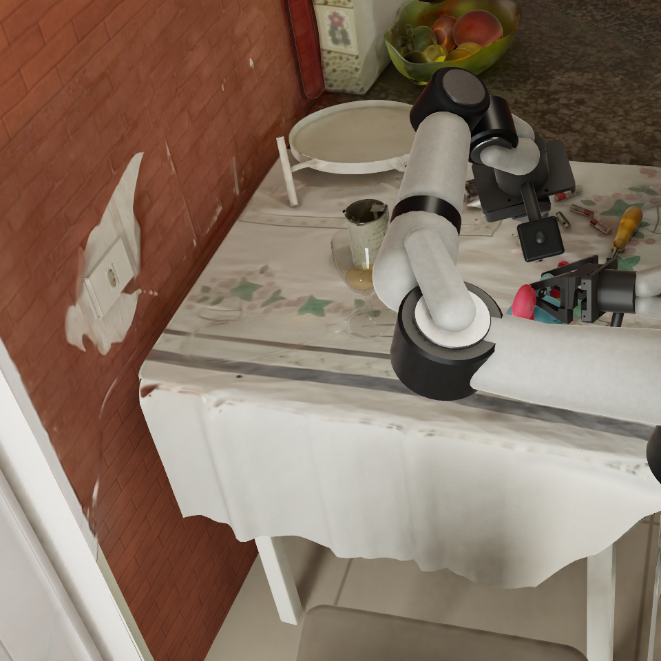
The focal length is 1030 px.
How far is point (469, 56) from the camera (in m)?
2.104
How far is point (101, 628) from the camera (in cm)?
196.2
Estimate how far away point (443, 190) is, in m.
0.936
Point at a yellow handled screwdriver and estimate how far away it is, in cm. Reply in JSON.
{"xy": [633, 217], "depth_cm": 168.7}
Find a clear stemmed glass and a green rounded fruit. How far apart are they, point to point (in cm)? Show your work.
Clear stemmed glass: at (352, 266), depth ≈ 155.5 cm
Green rounded fruit: at (416, 37), depth ≈ 226.0 cm
Gap in the image plane ≈ 59.4 cm
Depth gap = 226.0 - 155.5 = 70.5 cm
Distance = sqrt(gap in the image plane^2 + depth gap^2) = sqrt(59.4^2 + 70.5^2) = 92.2 cm
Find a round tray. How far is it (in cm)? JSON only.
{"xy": [356, 141], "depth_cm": 205.0}
